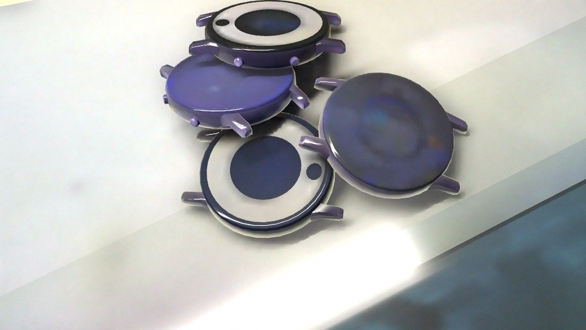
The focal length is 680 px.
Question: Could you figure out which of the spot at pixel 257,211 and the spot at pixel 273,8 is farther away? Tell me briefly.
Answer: The spot at pixel 273,8, I'd say.

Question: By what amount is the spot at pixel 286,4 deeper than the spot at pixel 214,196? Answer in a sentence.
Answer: It's 38mm deeper.

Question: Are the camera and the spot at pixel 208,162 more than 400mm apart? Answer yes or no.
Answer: no

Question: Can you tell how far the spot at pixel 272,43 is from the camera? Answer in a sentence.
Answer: It's roughly 244mm from the lens.

